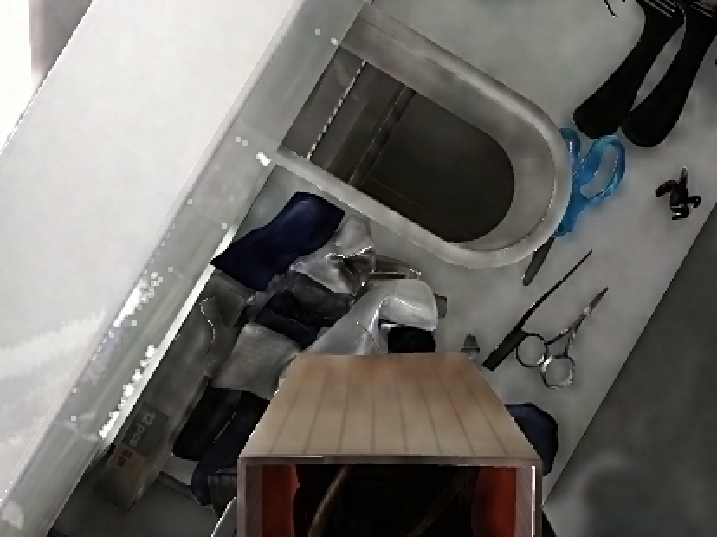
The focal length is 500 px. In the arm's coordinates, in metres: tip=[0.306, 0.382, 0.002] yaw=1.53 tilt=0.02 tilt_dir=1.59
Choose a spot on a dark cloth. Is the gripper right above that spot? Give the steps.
Dark cloth: at (316, 220)
Where the gripper would land: (384, 497)
Error right in the picture ≈ -0.038 m
Error up in the picture ≈ 0.078 m
Picture right, in the arm's axes = (cos(yaw), sin(yaw)) = (cos(1.53), sin(1.53)) = (0.041, 0.999)
Picture up, in the arm's axes = (-sin(yaw), cos(yaw)) = (-0.999, 0.041)
Move = error right * picture right + error up * picture up = -0.038 * (0.041, 0.999) + 0.078 * (-0.999, 0.041) = (-0.079, -0.035) m
New position = tip + move = (0.306, 0.382) + (-0.079, -0.035) = (0.227, 0.347) m
Distance to move = sqrt((-0.079)^2 + (-0.035)^2) = 0.086 m
Lined up (within 0.02 m)? 0.086 >= 0.02, so no
